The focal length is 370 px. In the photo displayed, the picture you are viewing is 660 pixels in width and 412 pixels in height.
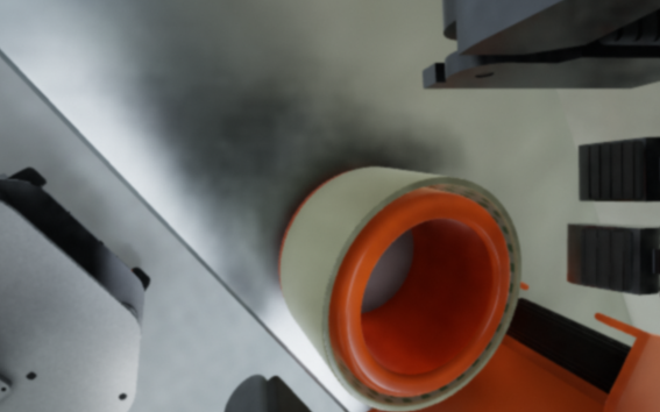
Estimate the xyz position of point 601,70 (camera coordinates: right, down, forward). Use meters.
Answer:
(0.047, -0.024, 0.066)

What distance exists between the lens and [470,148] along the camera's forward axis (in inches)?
7.20

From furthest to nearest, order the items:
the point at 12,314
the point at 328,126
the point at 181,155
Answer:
the point at 12,314, the point at 328,126, the point at 181,155

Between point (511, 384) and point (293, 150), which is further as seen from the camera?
point (511, 384)

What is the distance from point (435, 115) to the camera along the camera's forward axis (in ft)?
0.560

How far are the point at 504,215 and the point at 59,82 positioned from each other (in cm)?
15.1

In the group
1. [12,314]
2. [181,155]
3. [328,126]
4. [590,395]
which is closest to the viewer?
[181,155]

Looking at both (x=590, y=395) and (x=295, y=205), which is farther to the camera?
(x=590, y=395)

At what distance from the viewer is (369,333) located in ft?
0.501

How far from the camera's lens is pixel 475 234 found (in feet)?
0.427

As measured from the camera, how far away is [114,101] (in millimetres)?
117

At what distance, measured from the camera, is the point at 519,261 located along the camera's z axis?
0.139m

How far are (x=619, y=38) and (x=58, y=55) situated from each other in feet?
0.452

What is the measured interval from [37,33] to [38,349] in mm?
661

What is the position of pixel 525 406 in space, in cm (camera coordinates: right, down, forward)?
(9.0, 9.2, 17.4)

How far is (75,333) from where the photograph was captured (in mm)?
590

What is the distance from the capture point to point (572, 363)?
167mm

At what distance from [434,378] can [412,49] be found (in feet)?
0.430

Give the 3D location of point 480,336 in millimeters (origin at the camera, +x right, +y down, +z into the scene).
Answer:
(54, 47, 136)

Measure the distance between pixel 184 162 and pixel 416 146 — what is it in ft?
0.328

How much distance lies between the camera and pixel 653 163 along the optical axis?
0.132m

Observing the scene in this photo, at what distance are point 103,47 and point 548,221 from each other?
0.231m

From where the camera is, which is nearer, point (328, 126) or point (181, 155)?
point (181, 155)
